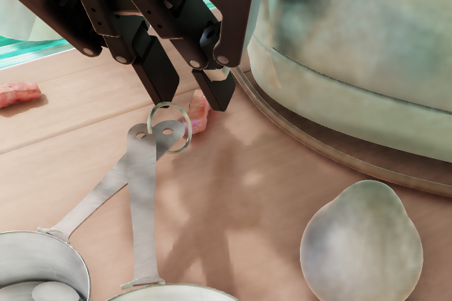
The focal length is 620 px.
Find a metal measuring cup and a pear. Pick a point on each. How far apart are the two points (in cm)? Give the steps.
Metal measuring cup: pixel (146, 184), depth ≈ 28.3 cm
Pear: pixel (388, 254), depth ≈ 24.2 cm
Gap across the image ≈ 10.5 cm
Depth gap = 28.3 - 24.2 = 4.1 cm
Straight-line distance = √(gap across the image² + depth gap²) = √(10.5² + 4.1²) = 11.3 cm
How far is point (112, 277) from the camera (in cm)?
28.9
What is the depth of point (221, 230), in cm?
31.1
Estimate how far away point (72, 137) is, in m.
0.36
